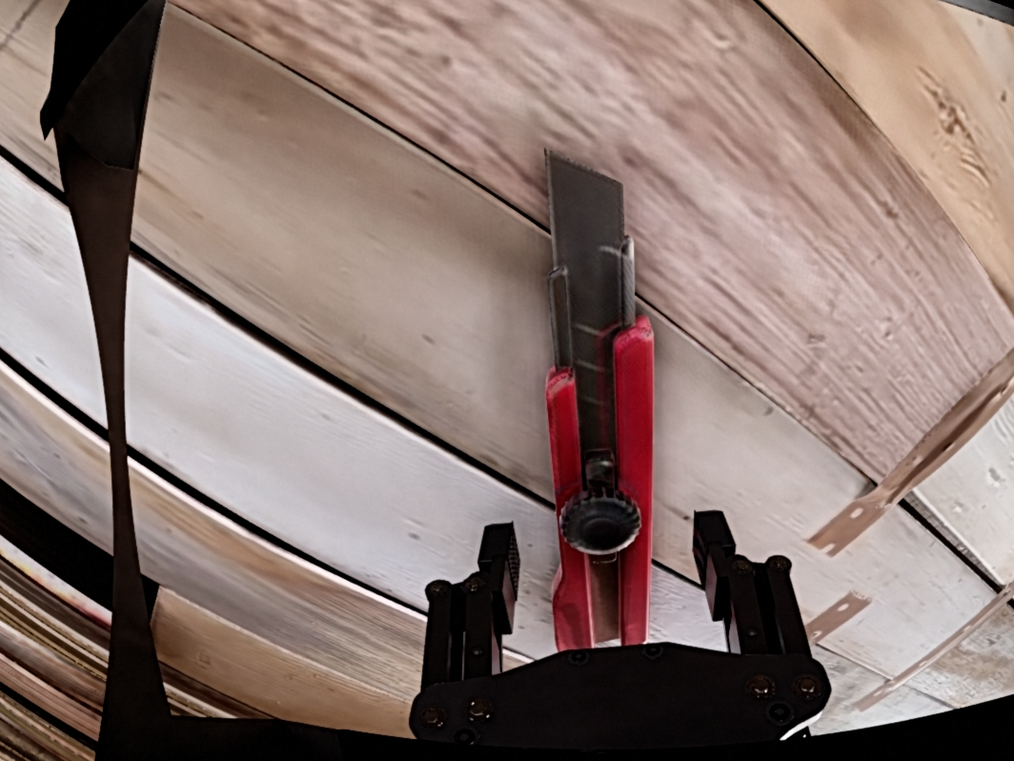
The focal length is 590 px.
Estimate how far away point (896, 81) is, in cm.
11.8
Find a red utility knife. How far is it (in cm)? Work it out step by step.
Location: (587, 398)
Endpoints: (546, 400), (653, 399)
Span in the image = √((653 − 546)² + (400 − 399)²) = 107 px
Actual span ≈ 2.8 cm
Depth = focal length × actual span ÷ span in the image = 590 × 2.8 ÷ 107 = 15.4 cm
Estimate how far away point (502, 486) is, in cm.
18.5
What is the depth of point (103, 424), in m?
0.17
